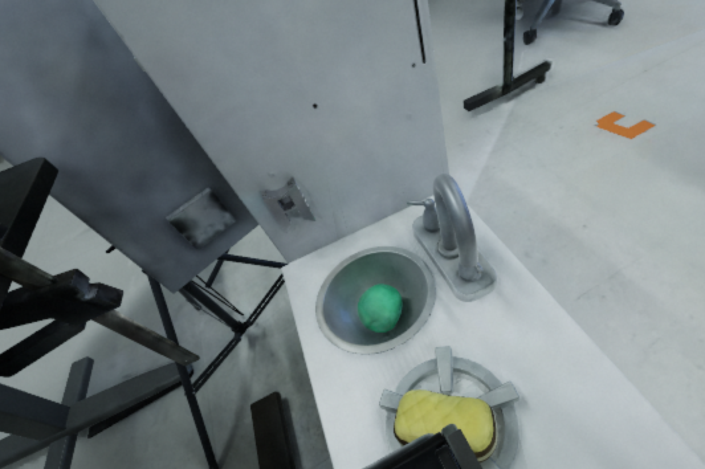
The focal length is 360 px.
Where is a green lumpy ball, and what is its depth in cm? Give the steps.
Pixel: (386, 301)
Opposite edges: (380, 283), (380, 332)
Span in pixels = 332 - 283 = 49 px
True span ~ 6.6 cm
Depth = focal length * true span / span in pixels = 360 * 6.6 / 49 = 48.5 cm
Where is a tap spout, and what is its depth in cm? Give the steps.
Pixel: (444, 194)
Opposite edges: (445, 173), (464, 267)
Span in pixels = sqrt((464 - 445)**2 + (267 - 173)**2) = 96 px
True span ~ 9.8 cm
Depth = focal length * true span / span in pixels = 360 * 9.8 / 96 = 36.8 cm
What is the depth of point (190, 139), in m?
0.589
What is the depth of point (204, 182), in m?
0.635
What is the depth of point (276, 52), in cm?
36.1
